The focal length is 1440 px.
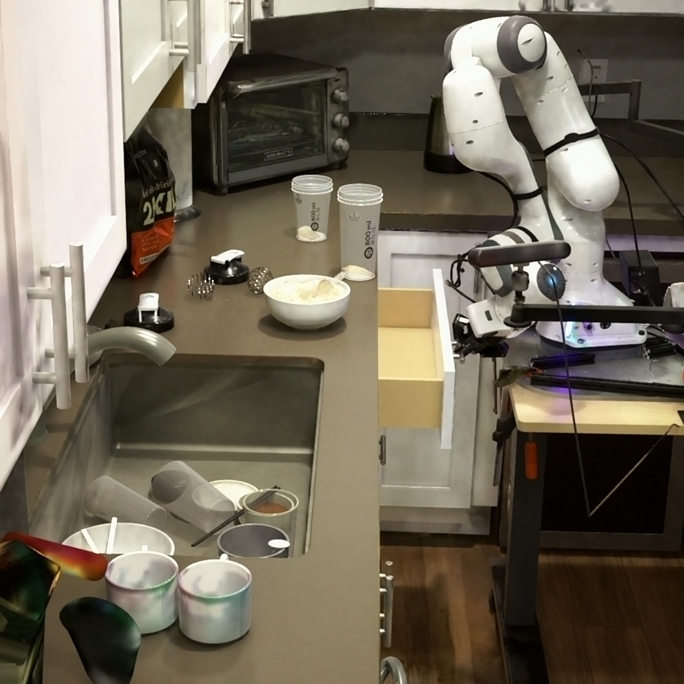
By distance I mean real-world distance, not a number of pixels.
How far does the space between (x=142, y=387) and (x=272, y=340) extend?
0.25m

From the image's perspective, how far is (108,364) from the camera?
2.59m

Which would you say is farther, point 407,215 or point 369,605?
point 407,215

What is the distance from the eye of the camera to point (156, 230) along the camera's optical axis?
3018mm

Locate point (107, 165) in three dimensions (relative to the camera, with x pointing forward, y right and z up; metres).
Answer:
(1.599, -0.260, 0.195)

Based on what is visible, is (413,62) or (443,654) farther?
(413,62)

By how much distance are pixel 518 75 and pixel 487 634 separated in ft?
4.62

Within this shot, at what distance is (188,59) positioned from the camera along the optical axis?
6.629 feet

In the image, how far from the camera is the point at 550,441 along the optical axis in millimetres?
3697

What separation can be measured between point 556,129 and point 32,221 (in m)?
1.71

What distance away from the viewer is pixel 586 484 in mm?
3738

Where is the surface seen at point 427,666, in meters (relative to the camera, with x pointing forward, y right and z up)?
(3.327, 0.196, -0.747)

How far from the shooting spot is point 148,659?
1693 mm

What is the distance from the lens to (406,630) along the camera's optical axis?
346.4cm

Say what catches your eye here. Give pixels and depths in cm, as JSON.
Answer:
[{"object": "tall clear cup", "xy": [368, 206], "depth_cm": 292.7}, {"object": "short clear cup", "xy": [313, 202], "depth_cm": 320.0}]

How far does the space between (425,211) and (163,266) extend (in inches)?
29.19

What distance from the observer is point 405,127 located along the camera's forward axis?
403.5 centimetres

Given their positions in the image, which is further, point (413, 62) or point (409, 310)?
point (413, 62)
